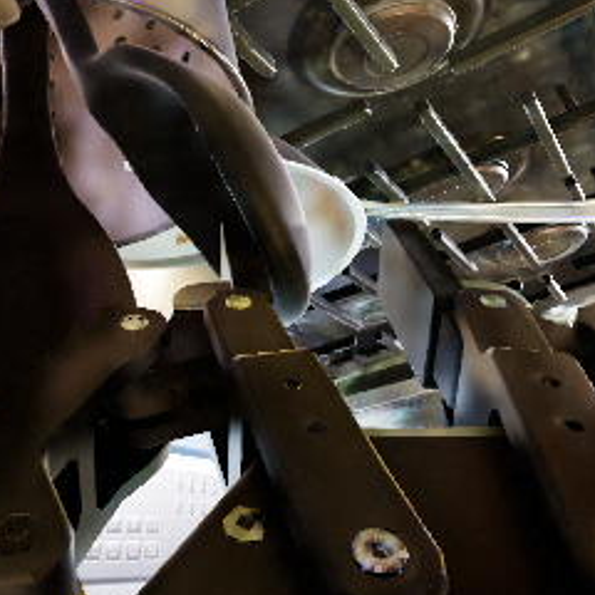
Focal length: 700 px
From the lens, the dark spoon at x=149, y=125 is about 194 mm away.
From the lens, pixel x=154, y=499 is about 627 mm away.
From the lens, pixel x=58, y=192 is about 222 mm away.
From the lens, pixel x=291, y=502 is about 81 mm away.
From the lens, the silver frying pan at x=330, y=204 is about 498 mm away.
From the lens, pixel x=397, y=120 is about 547 mm away.
